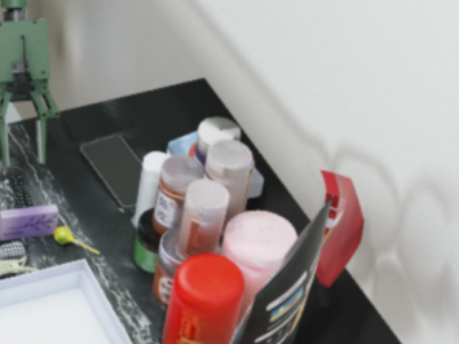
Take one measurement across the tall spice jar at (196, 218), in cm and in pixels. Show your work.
Real size ≈ 5.9 cm
Edge pixels: (182, 215), (223, 224)
Apparent size = √((223 - 182)² + (224 - 215)²) = 42 px
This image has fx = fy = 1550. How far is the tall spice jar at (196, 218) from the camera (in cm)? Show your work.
Distance = focal length · real size / apparent size = 1550 · 5.9 / 42 = 217.7 cm
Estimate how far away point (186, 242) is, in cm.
221.4
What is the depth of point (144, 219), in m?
2.346
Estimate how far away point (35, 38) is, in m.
2.404
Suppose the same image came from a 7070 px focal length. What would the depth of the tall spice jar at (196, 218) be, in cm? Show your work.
Distance = focal length · real size / apparent size = 7070 · 5.9 / 42 = 993.2 cm
